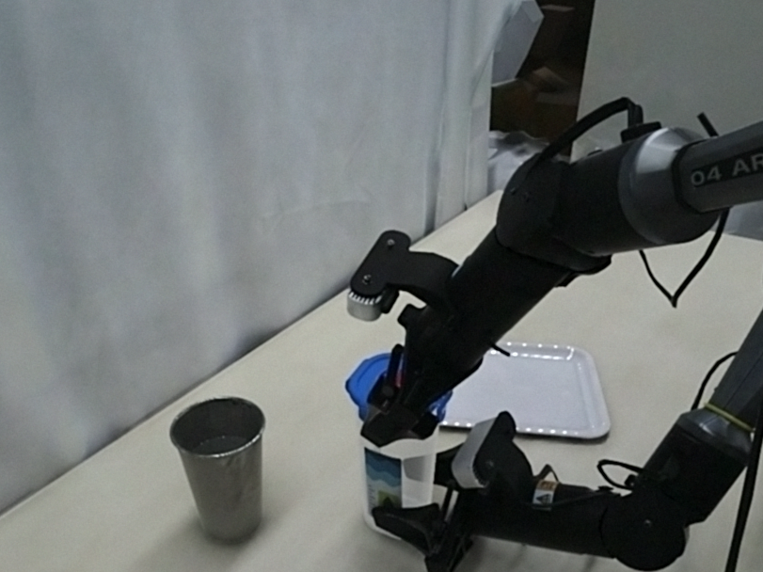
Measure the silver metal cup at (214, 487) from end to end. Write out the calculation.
True size ≈ 13.9 cm
Edges: (213, 538), (218, 396)
Size in pixels = √((218 − 213)² + (538 − 396)²) = 142 px
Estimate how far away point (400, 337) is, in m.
0.968
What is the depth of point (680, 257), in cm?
115.7
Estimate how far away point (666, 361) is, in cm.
89.0
